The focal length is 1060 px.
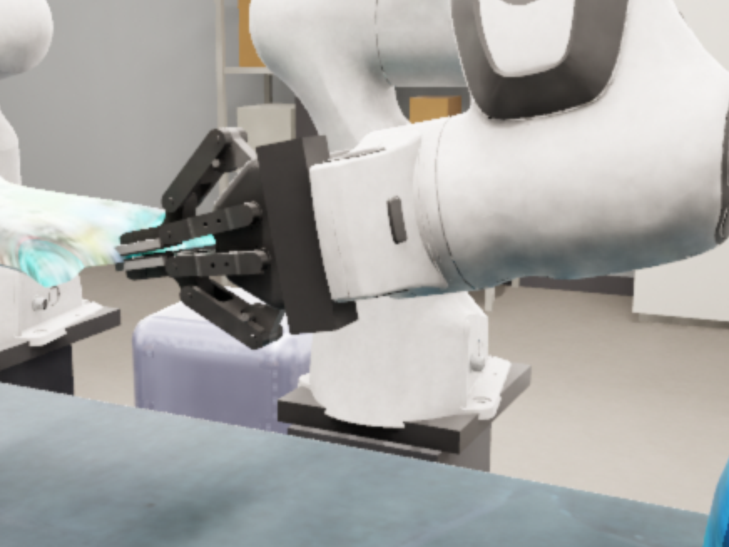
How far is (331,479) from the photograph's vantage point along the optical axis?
81.4 centimetres

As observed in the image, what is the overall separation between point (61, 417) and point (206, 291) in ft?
1.295

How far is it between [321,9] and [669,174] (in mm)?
458

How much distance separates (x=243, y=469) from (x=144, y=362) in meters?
0.365

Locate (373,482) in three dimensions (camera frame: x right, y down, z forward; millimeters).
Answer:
(7, 159, 809)

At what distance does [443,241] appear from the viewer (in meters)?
0.501

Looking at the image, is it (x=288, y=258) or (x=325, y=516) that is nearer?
(x=288, y=258)

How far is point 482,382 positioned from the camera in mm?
982

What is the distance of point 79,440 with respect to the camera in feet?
2.901

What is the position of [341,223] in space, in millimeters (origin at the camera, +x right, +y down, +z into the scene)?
(-10, -22, 470)

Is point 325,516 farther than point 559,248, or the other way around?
point 325,516

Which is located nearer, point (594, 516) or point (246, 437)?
point (594, 516)

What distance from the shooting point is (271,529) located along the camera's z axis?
72.8 centimetres

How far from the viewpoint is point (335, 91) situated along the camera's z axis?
2.824 ft

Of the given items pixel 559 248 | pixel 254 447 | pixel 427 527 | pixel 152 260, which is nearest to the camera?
pixel 559 248

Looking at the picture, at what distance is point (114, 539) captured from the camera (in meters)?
0.709

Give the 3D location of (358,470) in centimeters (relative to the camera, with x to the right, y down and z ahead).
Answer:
(-0.5, 15.4, 83.0)

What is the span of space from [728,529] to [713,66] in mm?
283

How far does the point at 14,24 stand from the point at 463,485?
1.983 ft

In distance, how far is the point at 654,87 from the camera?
46.7 cm

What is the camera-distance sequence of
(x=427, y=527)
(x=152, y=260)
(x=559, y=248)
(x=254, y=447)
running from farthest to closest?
(x=254, y=447)
(x=427, y=527)
(x=152, y=260)
(x=559, y=248)

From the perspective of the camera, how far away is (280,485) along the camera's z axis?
2.624 feet

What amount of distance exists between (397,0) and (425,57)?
0.161 ft
